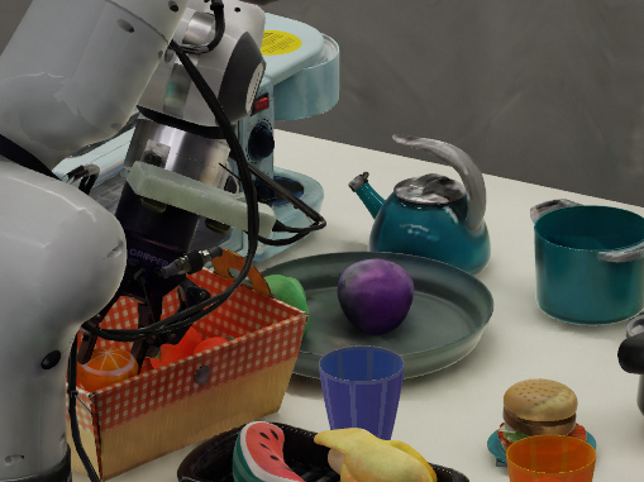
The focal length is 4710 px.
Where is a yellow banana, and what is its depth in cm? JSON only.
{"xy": [359, 468], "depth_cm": 413.0}
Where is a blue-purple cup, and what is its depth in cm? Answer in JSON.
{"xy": [356, 402], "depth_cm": 423.0}
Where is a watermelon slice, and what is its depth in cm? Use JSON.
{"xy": [262, 444], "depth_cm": 416.7}
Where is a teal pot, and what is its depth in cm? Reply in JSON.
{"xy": [587, 246], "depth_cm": 458.8}
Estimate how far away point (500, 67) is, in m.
5.349
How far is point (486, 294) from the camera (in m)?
4.497
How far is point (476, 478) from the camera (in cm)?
421.4
